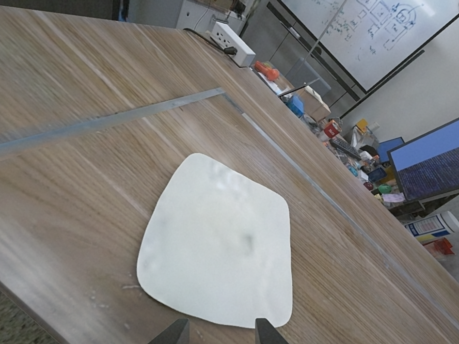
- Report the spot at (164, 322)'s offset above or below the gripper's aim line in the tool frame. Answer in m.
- 0.076 metres down
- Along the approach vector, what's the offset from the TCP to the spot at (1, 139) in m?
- About 0.115 metres
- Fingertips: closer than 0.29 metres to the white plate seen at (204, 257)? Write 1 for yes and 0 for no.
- 1
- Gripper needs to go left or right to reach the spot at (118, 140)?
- Left
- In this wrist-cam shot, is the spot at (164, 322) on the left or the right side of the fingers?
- Left
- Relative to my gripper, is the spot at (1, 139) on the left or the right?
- Left
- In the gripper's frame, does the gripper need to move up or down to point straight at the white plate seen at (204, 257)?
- Down
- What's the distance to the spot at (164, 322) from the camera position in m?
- About 0.185 metres
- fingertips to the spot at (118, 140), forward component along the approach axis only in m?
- About 0.182 metres
